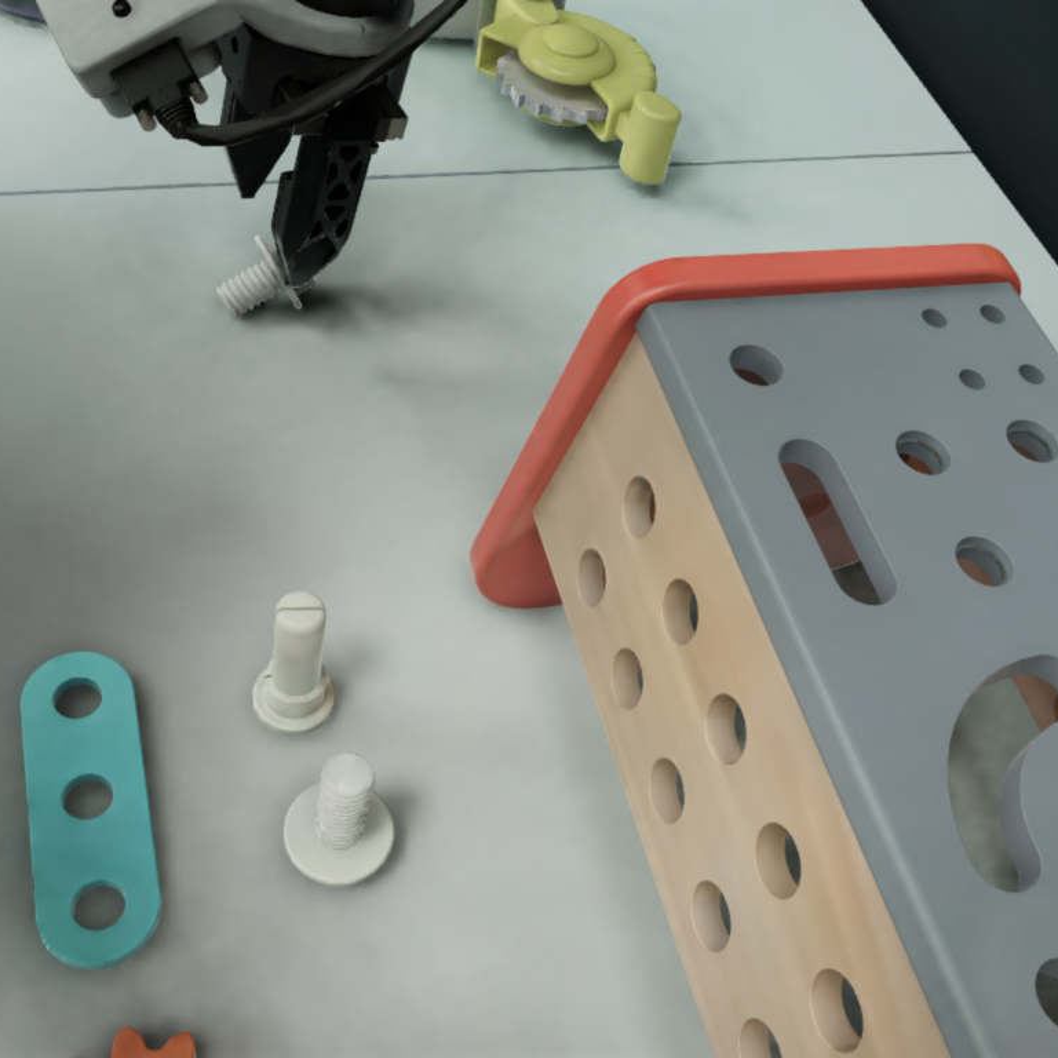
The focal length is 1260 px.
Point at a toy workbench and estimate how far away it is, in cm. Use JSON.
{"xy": [901, 400], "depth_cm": 34.1}
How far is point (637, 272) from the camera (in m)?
0.349
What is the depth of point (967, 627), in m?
0.298
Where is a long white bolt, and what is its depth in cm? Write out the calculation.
Position in the image: (356, 828)
Edges: (304, 792), (387, 858)
Apparent size = sqrt((387 - 304)^2 + (858 - 792)^2) = 106 px
Actual size: about 3.4 cm
Distance from the camera = focal length * actual size / apparent size = 1260 * 3.4 / 106 = 40.4 cm
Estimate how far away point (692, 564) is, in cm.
32.9
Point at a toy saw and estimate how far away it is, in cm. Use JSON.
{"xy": [532, 61], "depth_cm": 61.4}
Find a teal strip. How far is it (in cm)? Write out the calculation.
Position in the image: (61, 758)
Edges: (29, 814), (149, 806)
Apparent size = sqrt((149 - 29)^2 + (814 - 806)^2) = 120 px
Actual size: about 3.5 cm
Distance from the camera = focal length * actual size / apparent size = 1260 * 3.5 / 120 = 36.8 cm
